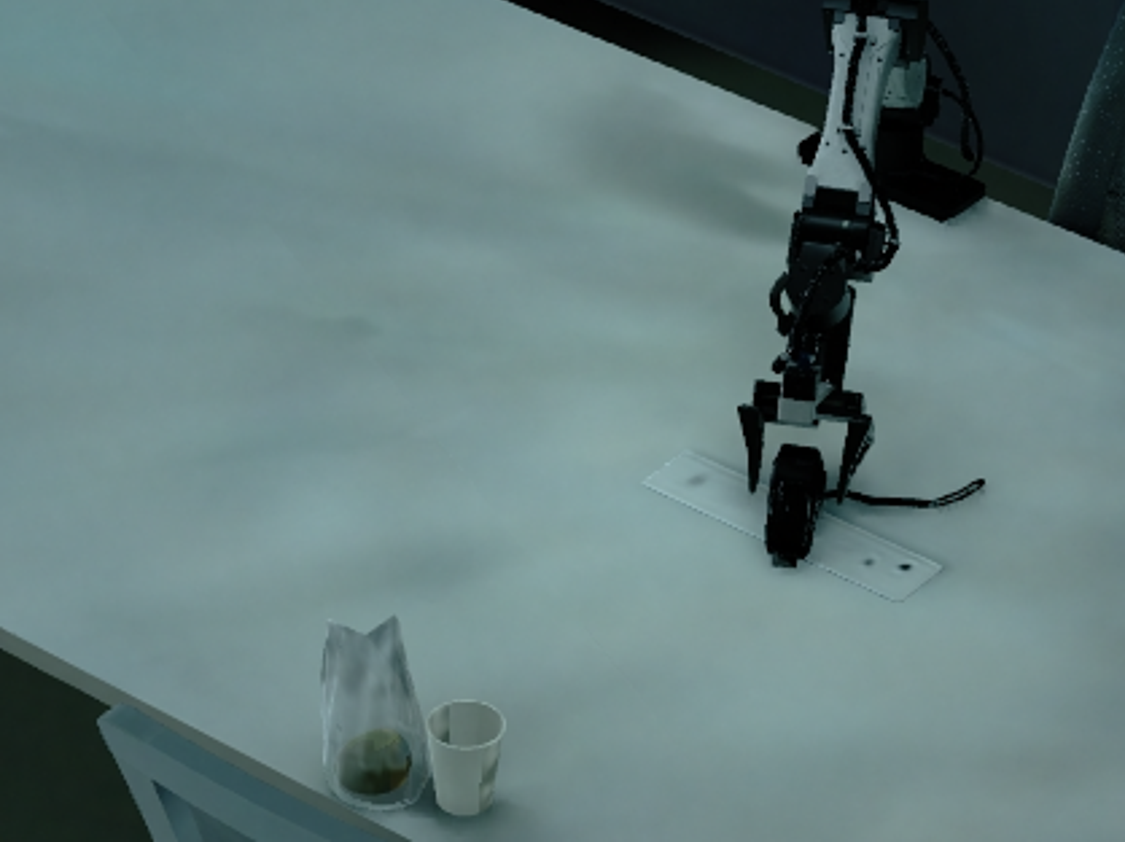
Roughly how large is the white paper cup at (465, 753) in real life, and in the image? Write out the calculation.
Physical size ~ 9.6 cm
Opposite edges: (465, 700), (465, 814)
Size in pixels = 814 - 700 = 114 px
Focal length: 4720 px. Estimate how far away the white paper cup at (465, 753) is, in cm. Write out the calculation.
Depth = focal length * physical size / size in pixels = 4720 * 9.6 / 114 = 397.5 cm
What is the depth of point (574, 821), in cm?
399.5
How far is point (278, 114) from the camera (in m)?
4.946
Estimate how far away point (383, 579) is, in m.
4.268
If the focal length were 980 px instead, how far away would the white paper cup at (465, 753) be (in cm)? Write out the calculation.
Depth = focal length * physical size / size in pixels = 980 * 9.6 / 114 = 82.5 cm
